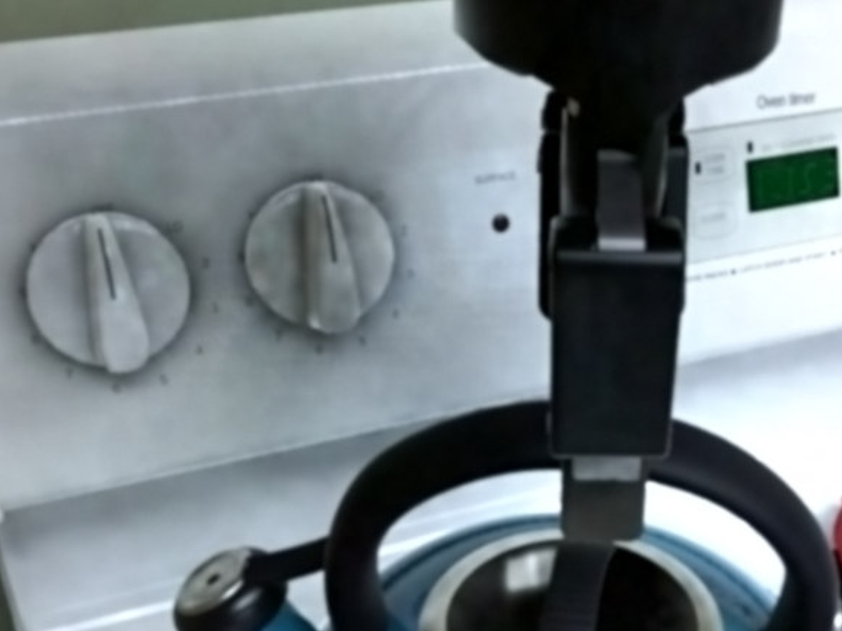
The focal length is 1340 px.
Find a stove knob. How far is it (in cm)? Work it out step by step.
Pixel: (308, 265)
Opposite edges: (267, 202), (371, 306)
Size in the image = √((371 − 267)² + (306 − 202)²) = 147 px
Actual size ≈ 5.2 cm
Depth = focal length × actual size / size in the image = 1340 × 5.2 / 147 = 47.4 cm
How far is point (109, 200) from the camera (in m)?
0.451
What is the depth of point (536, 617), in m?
0.448
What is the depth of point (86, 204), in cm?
44.9
